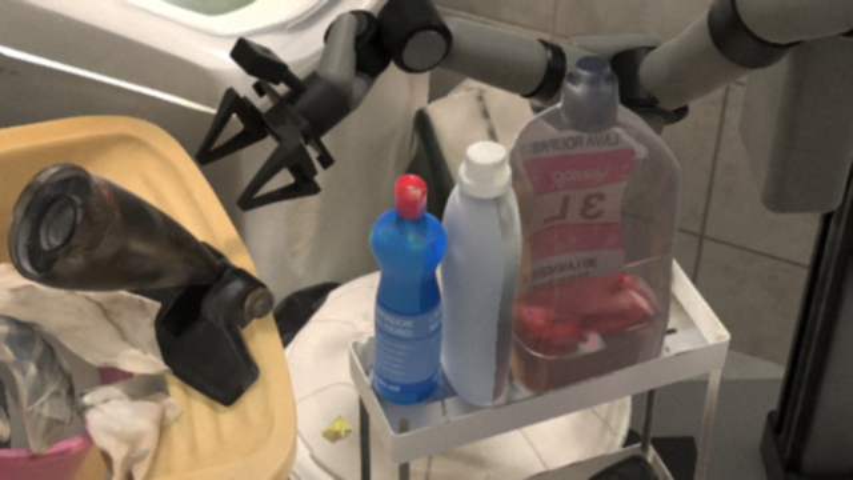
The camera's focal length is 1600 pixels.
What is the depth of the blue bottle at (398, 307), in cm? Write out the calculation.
Real size ≈ 6.0 cm
Endpoints: (374, 307), (442, 307)
Apparent size = 442 − 374 = 68 px
Distance from the camera = focal length × real size ÷ apparent size = 1600 × 6.0 ÷ 68 = 141.2 cm
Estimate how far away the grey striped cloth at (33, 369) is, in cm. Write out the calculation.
Real size ≈ 12.2 cm
Endpoints: (12, 317), (61, 435)
Apparent size = √((61 − 12)² + (435 − 317)²) = 128 px
Distance from the camera = focal length × real size ÷ apparent size = 1600 × 12.2 ÷ 128 = 152.5 cm
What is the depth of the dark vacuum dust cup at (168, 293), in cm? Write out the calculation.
Real size ≈ 26.4 cm
Endpoints: (20, 195), (250, 348)
Apparent size = √((250 − 20)² + (348 − 195)²) = 276 px
Distance from the camera = focal length × real size ÷ apparent size = 1600 × 26.4 ÷ 276 = 153.0 cm
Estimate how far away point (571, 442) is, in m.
1.876
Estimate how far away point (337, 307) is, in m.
2.045
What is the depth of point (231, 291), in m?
1.600
